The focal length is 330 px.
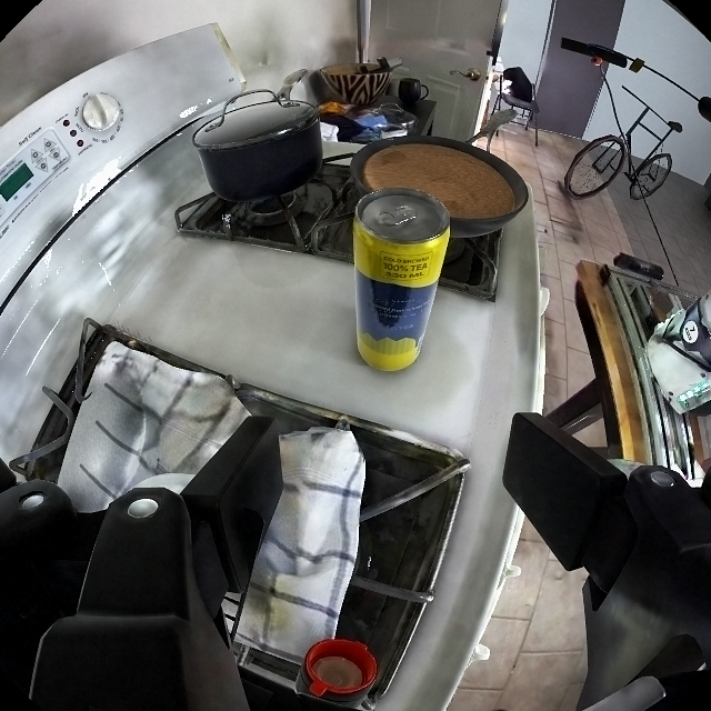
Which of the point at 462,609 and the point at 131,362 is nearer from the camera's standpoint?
the point at 462,609

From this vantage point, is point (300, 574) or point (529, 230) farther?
point (529, 230)

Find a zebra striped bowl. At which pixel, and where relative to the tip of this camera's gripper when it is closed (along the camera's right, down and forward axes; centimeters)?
(340,80), offset (-6.5, -102.0, 80.5)

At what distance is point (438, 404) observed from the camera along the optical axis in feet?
0.884

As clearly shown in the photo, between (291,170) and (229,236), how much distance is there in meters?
0.115

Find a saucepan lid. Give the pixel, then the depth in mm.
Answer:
(287, 112), 314 mm

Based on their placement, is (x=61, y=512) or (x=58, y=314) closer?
(x=61, y=512)

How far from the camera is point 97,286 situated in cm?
34.6

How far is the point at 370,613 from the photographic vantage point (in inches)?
8.04

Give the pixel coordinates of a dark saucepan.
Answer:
(304,147)

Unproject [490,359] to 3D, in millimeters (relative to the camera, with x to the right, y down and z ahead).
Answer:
(128, 4, 292)

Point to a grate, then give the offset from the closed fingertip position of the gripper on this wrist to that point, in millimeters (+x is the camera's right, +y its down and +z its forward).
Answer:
[386, 507], offset (9, 75, 114)

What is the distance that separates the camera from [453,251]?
390 millimetres

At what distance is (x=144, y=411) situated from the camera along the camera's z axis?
0.228 meters

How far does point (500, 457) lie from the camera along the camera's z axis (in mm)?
244

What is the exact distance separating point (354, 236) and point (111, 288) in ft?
1.243

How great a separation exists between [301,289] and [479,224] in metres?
0.191

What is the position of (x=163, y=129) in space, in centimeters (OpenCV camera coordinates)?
(-26.9, -31.8, 32.5)

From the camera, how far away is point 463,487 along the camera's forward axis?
237 millimetres

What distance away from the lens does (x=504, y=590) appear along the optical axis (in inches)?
33.74

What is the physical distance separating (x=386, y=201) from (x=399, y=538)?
0.246m

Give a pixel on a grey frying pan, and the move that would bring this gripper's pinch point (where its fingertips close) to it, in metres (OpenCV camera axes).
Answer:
(520, 194), offset (0.180, -0.209, 0.229)
